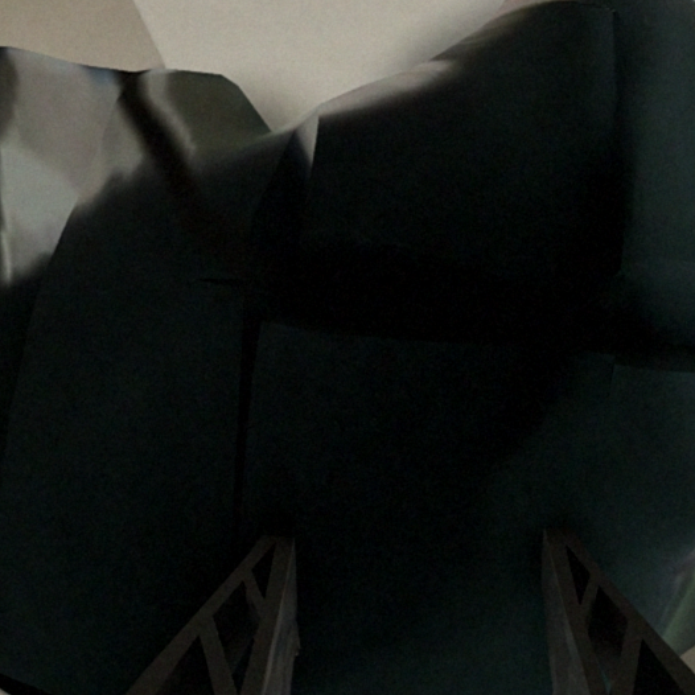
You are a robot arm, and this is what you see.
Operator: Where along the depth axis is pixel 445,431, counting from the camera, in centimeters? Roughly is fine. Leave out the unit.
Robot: 12
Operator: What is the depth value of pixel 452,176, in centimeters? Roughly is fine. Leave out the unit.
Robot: 12
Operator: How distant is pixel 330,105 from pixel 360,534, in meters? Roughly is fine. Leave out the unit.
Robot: 0.06
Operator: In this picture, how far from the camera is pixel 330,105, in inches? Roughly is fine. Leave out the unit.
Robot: 5
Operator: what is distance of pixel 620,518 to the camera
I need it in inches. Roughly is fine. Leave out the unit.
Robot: 5
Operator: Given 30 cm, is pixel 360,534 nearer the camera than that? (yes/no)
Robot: yes
